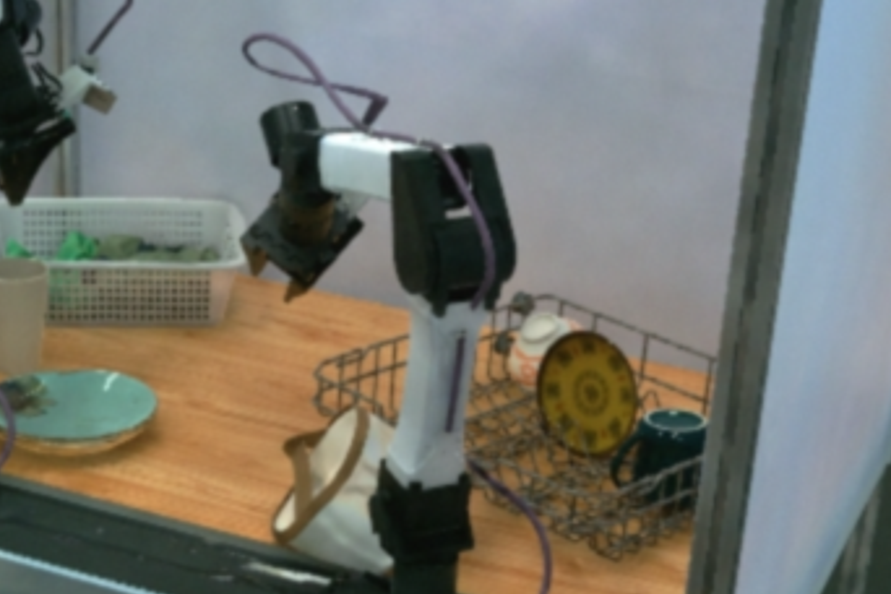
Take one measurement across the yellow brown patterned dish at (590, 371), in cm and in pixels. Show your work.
Actual span: about 14.1 cm
Edge pixels: (587, 331), (587, 450)
Span in pixels = 450 - 331 = 119 px
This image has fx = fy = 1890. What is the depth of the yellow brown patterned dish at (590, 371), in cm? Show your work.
Distance from the camera = focal length * actual span / span in pixels = 1890 * 14.1 / 119 = 223.9 cm
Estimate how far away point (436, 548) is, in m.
1.785
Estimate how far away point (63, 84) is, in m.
2.195
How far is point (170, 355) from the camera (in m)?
2.421
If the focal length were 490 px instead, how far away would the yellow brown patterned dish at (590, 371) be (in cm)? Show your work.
Distance from the camera = focal length * actual span / span in pixels = 490 * 14.1 / 119 = 58.1 cm
